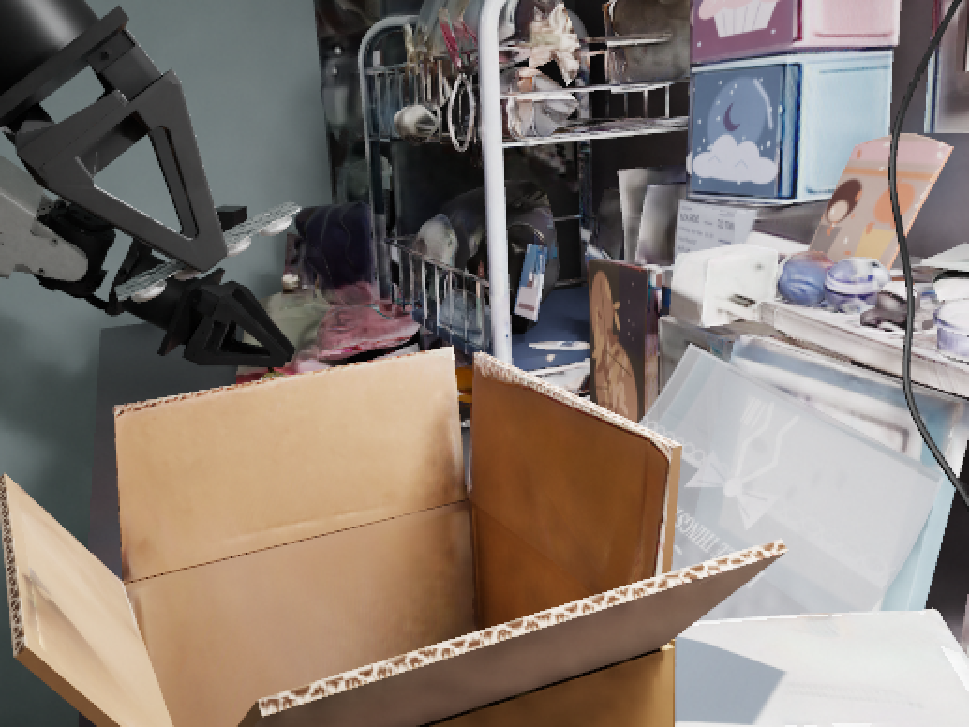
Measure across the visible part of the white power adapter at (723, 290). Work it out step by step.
Actual span ≈ 4.7 cm
Endpoints: (723, 247), (723, 324)
Span in the image = 324 - 247 = 77 px
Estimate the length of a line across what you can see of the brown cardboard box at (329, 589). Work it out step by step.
Actual span ≈ 19.5 cm
Endpoints: (7, 589), (738, 589)
Span in the image = 738 - 7 = 731 px
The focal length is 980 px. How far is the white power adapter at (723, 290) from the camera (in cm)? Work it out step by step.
Distance = focal length * actual span / span in the image = 980 * 4.7 / 77 = 59.8 cm
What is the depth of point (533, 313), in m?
0.783
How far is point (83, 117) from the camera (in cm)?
37.2
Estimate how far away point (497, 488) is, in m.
0.395
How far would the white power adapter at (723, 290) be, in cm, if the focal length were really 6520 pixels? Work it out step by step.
Distance = focal length * actual span / span in the image = 6520 * 4.7 / 77 = 398.0 cm
